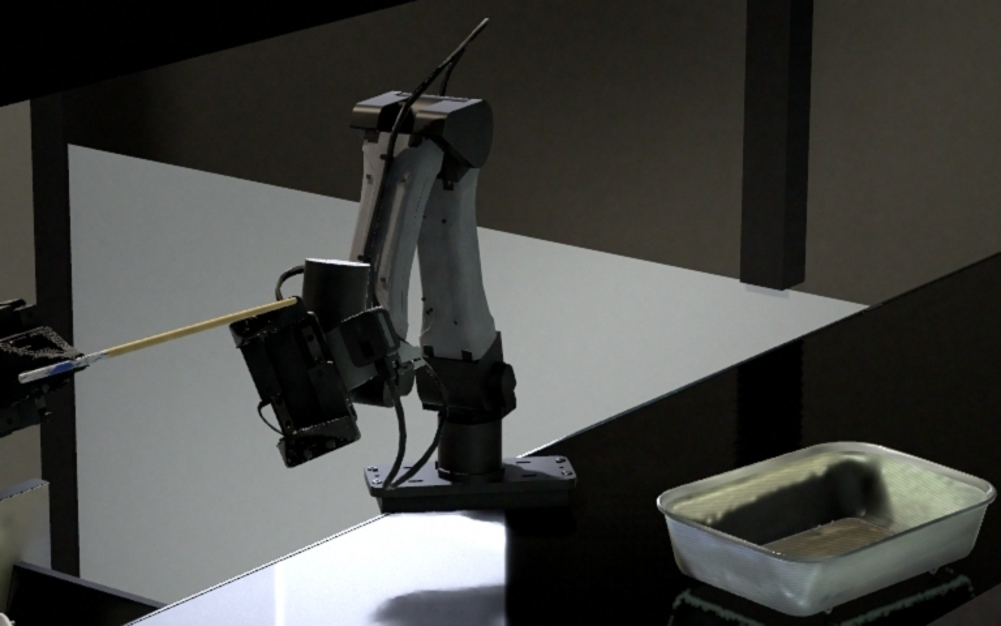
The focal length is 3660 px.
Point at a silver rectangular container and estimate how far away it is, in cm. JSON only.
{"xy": [800, 513], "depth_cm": 344.3}
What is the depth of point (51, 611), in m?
3.678
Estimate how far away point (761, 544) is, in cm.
340.0
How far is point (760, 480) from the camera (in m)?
3.418
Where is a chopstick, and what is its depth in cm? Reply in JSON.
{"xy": [44, 371], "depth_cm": 287.3}
